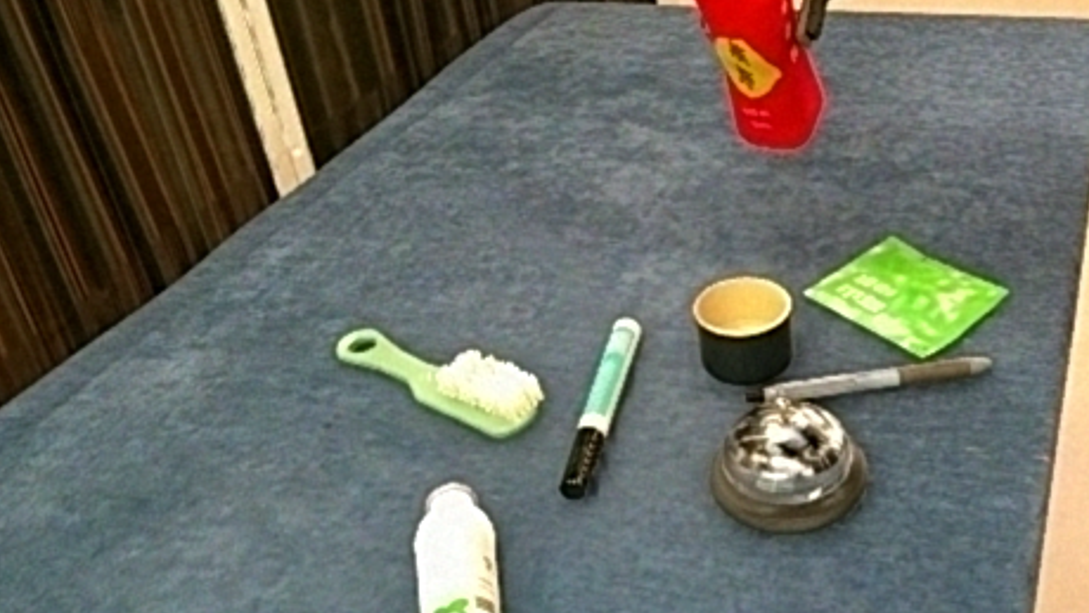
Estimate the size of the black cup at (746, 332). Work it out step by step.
Physical size ≈ 5.7 cm
Opposite edges: (696, 332), (793, 332)
Size in the image = 793 − 696 = 97 px
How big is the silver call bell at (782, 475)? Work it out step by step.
Physical size ≈ 7.3 cm
Opposite edges: (736, 522), (837, 421)
Size in the image = √((837 − 736)² + (522 − 421)²) = 143 px
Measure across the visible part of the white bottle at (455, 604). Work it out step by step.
Physical size ≈ 3.5 cm
Opposite edges: (421, 606), (499, 602)
Size in the image = √((499 − 421)² + (606 − 602)²) = 78 px
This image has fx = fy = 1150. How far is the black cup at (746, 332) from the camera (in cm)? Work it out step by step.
Distance = focal length × physical size / size in the image = 1150 × 5.7 / 97 = 67.6 cm
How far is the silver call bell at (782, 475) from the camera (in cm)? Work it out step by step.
Distance = focal length × physical size / size in the image = 1150 × 7.3 / 143 = 58.7 cm
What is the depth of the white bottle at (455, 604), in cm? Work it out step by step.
Distance = focal length × physical size / size in the image = 1150 × 3.5 / 78 = 51.6 cm
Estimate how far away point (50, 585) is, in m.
0.60
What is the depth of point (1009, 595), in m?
0.53
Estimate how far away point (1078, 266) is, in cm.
75.2
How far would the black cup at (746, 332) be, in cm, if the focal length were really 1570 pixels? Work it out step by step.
Distance = focal length × physical size / size in the image = 1570 × 5.7 / 97 = 92.3 cm
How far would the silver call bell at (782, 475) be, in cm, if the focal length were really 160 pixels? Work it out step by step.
Distance = focal length × physical size / size in the image = 160 × 7.3 / 143 = 8.2 cm
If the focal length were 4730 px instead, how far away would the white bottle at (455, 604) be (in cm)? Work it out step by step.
Distance = focal length × physical size / size in the image = 4730 × 3.5 / 78 = 212.2 cm
